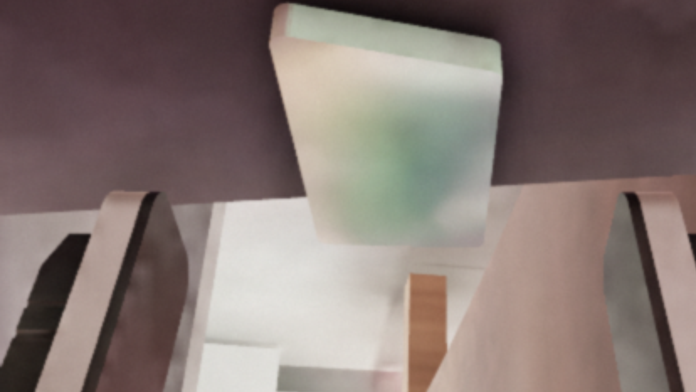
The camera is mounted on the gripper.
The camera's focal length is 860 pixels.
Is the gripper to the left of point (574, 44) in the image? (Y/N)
Y

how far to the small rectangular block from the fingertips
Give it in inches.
about 0.6 in

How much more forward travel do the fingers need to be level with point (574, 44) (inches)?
about 0.7 in

